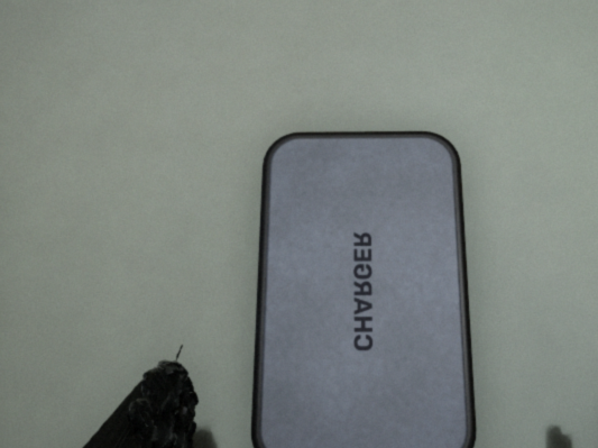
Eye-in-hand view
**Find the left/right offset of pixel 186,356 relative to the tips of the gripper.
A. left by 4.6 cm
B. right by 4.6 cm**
A

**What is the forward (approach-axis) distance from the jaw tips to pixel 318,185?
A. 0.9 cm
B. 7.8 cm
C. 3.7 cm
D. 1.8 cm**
C

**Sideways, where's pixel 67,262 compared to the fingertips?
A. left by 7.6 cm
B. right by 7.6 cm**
A

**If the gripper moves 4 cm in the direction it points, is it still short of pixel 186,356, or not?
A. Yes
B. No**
B

